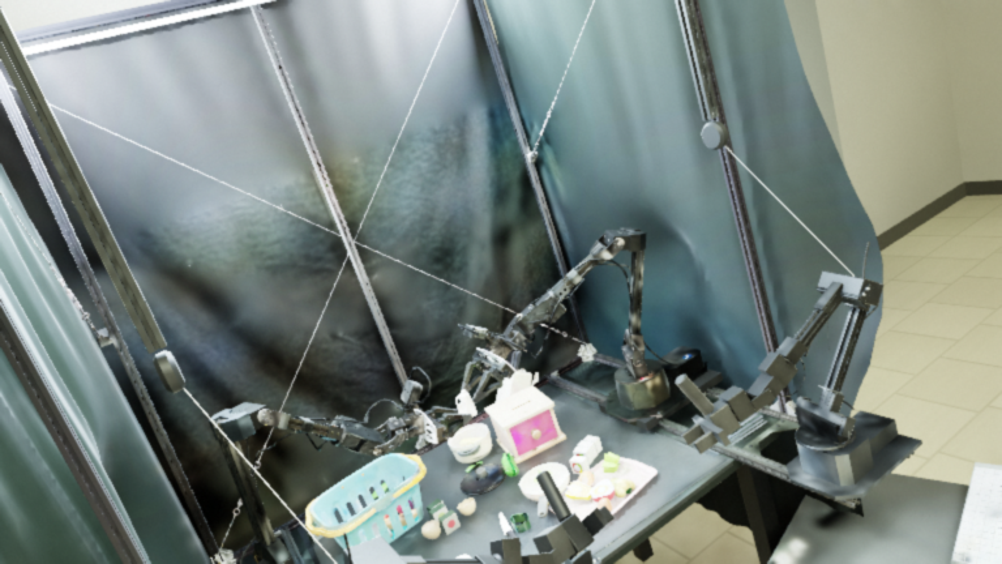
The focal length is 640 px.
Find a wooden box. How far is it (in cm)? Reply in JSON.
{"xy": [514, 430], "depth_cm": 161.2}
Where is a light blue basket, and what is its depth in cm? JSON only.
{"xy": [342, 495], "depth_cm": 153.7}
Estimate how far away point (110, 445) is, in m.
1.17
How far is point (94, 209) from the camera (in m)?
0.69
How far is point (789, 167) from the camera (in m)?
1.24
